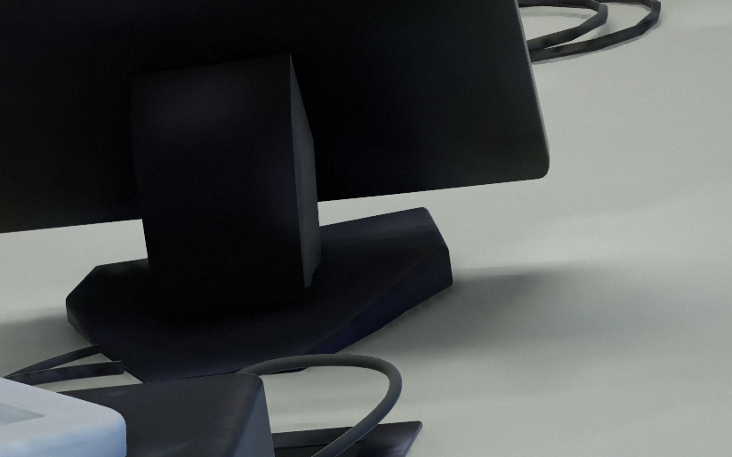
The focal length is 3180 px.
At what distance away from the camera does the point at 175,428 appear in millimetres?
969

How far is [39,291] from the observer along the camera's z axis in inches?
57.39

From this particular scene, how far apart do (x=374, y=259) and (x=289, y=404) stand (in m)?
0.148

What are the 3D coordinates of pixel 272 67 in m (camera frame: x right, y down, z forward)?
(-0.038, -0.066, 1.303)

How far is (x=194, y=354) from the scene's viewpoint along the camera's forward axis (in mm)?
1314

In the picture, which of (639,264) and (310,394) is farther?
(639,264)

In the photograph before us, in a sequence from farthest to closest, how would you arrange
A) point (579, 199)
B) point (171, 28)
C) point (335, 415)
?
1. point (579, 199)
2. point (171, 28)
3. point (335, 415)

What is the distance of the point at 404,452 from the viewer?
1.145 m

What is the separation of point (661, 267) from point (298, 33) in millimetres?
189

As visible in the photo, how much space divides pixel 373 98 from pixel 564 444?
24.2 centimetres

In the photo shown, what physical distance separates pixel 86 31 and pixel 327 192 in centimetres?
14.1

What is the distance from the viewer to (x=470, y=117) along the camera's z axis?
1.336 m

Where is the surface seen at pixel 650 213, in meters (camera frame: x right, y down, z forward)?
(0.129, -0.007, 1.441)

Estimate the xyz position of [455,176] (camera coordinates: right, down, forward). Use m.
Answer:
(0.039, -0.022, 1.367)

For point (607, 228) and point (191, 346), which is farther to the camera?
point (607, 228)

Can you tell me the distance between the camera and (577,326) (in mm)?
1279

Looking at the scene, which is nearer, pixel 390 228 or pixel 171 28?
pixel 171 28

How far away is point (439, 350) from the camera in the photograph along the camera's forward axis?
1272 millimetres

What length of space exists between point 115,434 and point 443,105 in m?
0.421

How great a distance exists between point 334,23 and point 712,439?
26.9 centimetres

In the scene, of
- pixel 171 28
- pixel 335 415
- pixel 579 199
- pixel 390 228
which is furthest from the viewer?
pixel 579 199

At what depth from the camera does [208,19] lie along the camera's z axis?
128.9cm

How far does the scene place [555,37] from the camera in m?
1.825
